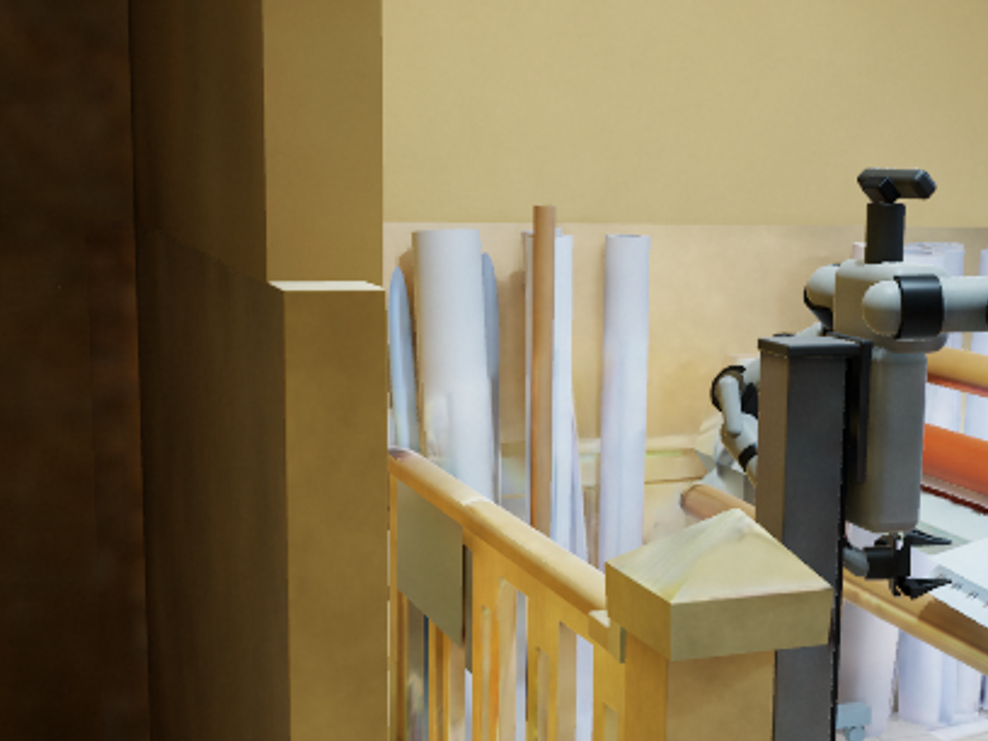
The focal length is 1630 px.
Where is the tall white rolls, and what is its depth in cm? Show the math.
Location: (458, 362)
Endpoints: (418, 367), (486, 364)
Span in the image = sqrt((486 - 418)**2 + (367 - 364)**2) = 68 px
Actual span ~ 15.2 cm
Distance = focal length * actual span / span in the image = 1630 * 15.2 / 68 = 364.4 cm
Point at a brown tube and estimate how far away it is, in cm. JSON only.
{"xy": [546, 362], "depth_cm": 367.7}
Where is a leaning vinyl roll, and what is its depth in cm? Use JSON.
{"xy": [628, 301], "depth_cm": 388.1}
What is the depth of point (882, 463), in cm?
247.7
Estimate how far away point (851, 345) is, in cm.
245.6
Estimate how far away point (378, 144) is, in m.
1.94
